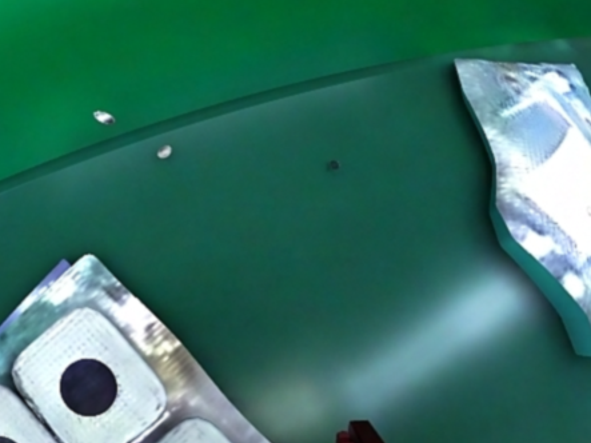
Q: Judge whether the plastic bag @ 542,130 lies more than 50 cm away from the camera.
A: No
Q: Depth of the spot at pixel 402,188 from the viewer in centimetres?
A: 19.8
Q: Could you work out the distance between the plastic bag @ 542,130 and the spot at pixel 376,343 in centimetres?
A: 13.3
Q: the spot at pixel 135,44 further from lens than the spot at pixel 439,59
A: No
